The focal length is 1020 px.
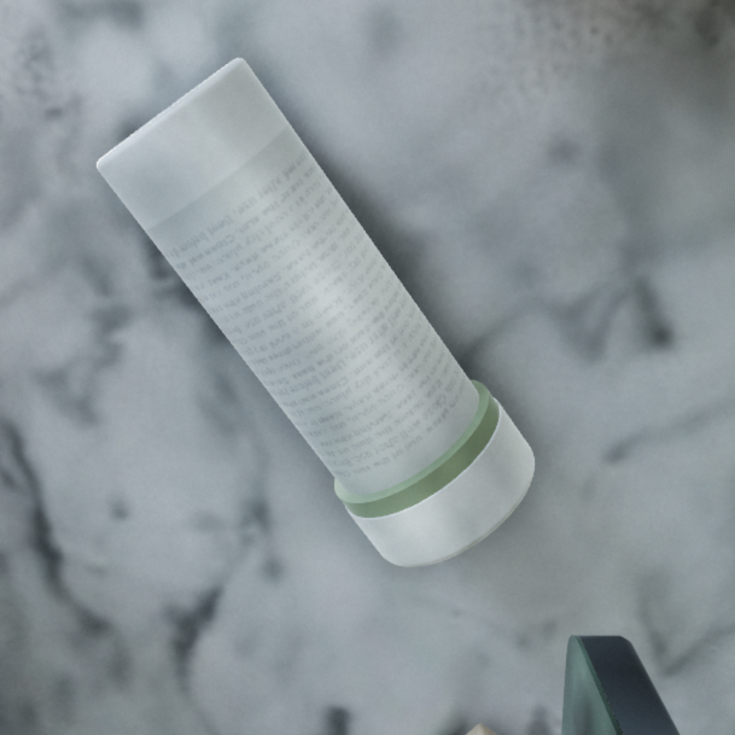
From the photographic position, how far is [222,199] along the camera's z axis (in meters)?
0.151

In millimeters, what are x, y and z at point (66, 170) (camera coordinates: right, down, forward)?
(-54, -35, 179)

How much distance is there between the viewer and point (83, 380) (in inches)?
7.67

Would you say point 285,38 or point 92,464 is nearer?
point 285,38

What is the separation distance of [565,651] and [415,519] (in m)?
0.071

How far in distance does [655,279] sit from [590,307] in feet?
0.041

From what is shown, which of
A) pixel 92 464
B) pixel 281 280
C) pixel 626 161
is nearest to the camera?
pixel 281 280

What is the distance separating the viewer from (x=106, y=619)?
21.7 cm

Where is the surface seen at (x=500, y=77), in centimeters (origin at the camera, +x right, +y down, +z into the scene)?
(2.3, -5.0, 17.4)

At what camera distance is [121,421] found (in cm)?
19.8

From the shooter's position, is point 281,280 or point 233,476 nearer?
point 281,280

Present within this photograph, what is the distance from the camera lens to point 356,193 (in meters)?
0.182

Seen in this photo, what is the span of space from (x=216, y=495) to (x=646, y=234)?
0.318ft

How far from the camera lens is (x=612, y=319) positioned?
192 mm

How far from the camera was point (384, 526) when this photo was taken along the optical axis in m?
0.174

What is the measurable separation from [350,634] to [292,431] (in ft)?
0.162

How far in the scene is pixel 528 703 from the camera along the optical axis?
0.227 metres
